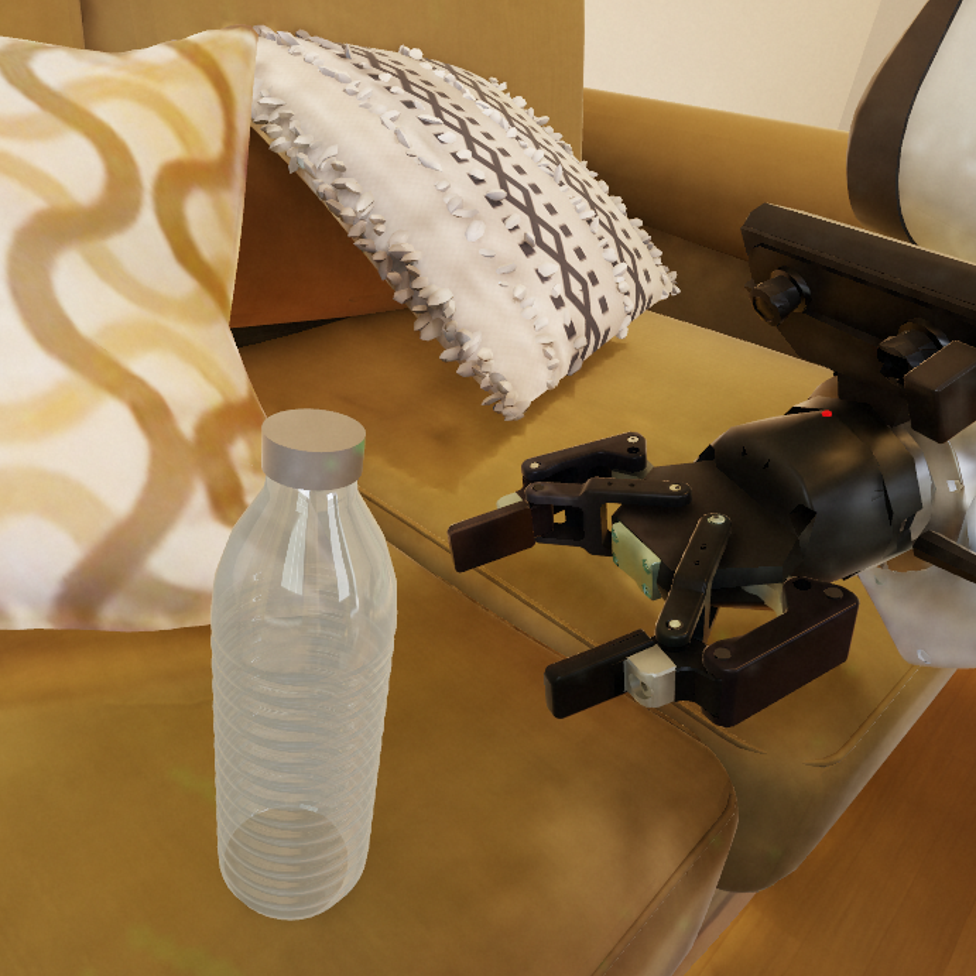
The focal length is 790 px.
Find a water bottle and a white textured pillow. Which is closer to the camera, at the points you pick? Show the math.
Water bottle: at (291, 572), depth: about 22.4 cm
White textured pillow: at (417, 170), depth: about 60.5 cm
Comparison: 22.4 < 60.5
Closer to the camera: water bottle
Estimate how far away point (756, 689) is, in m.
0.250
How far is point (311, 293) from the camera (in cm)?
82.0
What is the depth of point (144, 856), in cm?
31.3
